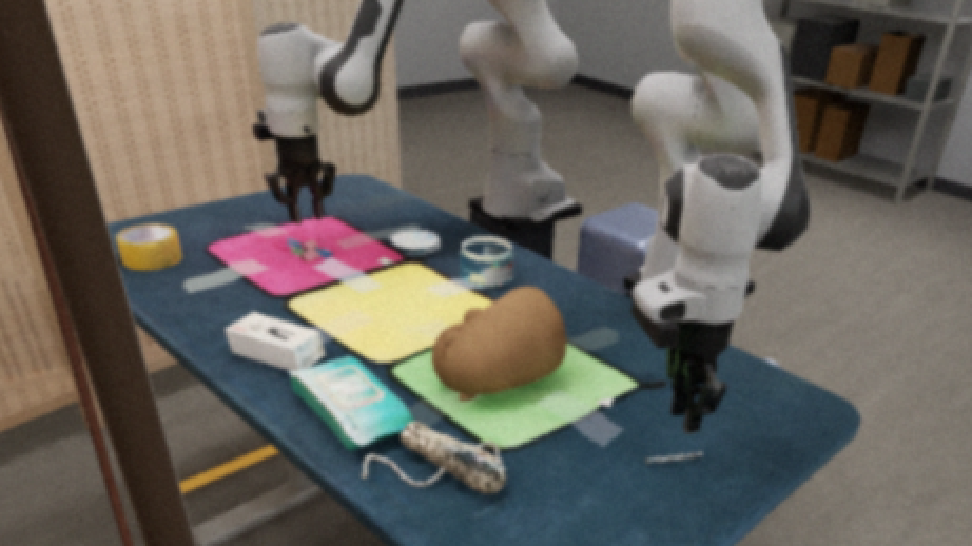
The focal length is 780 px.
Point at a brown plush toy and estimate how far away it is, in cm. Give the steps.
Location: (502, 351)
Edges: (434, 374), (562, 318)
Size in pixels = √((562 − 434)² + (374 − 318)²) = 140 px
Physical size ≈ 20.7 cm
Depth = focal length × physical size / size in pixels = 780 × 20.7 / 140 = 115.3 cm
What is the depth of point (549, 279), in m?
1.530
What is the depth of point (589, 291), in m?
1.498
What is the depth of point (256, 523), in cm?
190.0
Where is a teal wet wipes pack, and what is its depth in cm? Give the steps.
Location: (346, 403)
Edges: (324, 421), (374, 375)
Size in pixels = √((374 − 324)² + (421 − 375)²) = 68 px
Physical size ≈ 9.9 cm
Depth = focal length × physical size / size in pixels = 780 × 9.9 / 68 = 113.6 cm
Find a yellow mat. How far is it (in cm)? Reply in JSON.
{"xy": [384, 323], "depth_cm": 132.5}
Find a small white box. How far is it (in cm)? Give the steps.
Location: (260, 334)
Edges: (227, 328), (322, 356)
Size in pixels = √((322 − 227)² + (356 − 328)²) = 99 px
Physical size ≈ 14.4 cm
Depth = focal length × physical size / size in pixels = 780 × 14.4 / 99 = 113.5 cm
